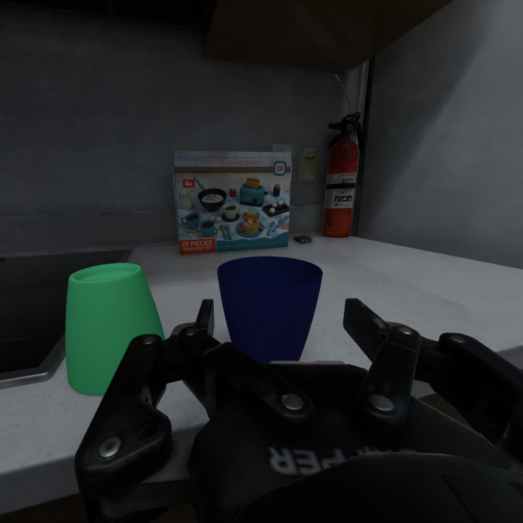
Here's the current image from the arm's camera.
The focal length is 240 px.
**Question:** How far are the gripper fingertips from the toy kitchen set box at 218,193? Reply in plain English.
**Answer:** Measured at the fingertips, my distance to the toy kitchen set box at 218,193 is 44.5 cm.

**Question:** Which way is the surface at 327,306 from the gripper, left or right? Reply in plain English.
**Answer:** Horizontally, the surface at 327,306 is offset from the gripper to the right.

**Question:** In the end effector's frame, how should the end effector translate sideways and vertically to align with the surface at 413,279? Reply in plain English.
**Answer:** The alignment correction needed for the surface at 413,279 in the gripper's frame is 25.8 cm right and 5.6 cm down.

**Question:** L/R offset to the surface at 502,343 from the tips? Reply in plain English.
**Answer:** To line the gripper up with the surface at 502,343, it needs to move 21.2 cm right.

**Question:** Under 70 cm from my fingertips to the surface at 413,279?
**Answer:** yes

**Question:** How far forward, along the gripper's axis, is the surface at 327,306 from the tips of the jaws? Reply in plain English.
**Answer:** Depth-wise, along the approach, the surface at 327,306 lies in front of the fingers by 11.5 cm.

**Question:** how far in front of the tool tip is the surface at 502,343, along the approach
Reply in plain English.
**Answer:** For the fingertips to be even with the surface at 502,343, the arm must advance 3.3 cm.

